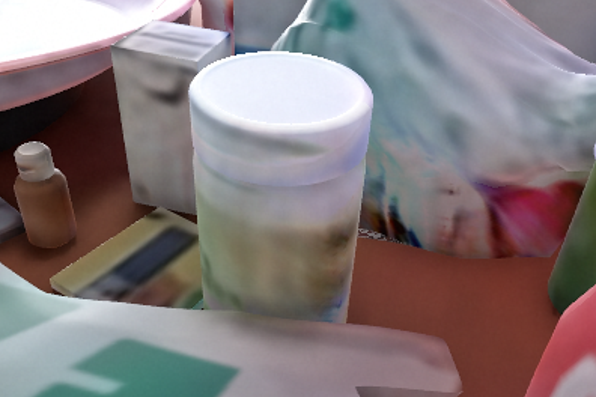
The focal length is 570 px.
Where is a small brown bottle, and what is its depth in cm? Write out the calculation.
Location: (47, 229)
Edges: (29, 143), (55, 246)
Size in pixels = √((55 − 29)² + (246 − 143)²) = 106 px
Physical size ≈ 4.2 cm
Distance = focal length × physical size ÷ size in pixels = 570 × 4.2 ÷ 106 = 22.6 cm
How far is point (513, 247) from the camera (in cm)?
24.7
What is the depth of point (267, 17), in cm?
26.2
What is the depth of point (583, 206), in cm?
20.7
